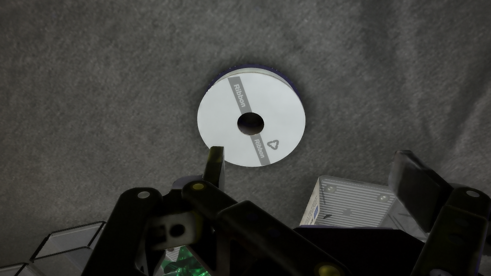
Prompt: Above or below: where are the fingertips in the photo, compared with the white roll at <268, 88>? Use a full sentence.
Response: The fingertips appear below the white roll at <268, 88> in the photo.

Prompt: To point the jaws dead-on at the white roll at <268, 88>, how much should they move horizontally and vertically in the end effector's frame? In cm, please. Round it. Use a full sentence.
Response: Aiming the tool tip at the white roll at <268, 88> without moving forward requires 2 cm to the left and 2 cm up.

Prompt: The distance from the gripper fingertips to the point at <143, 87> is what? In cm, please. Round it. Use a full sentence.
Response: Measured at the fingertips, my distance to the point at <143, 87> is 15 cm.

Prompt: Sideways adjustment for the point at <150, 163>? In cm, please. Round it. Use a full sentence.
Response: Lining my fingers up with the point at <150, 163> takes a sideways move of 12 cm to the left.

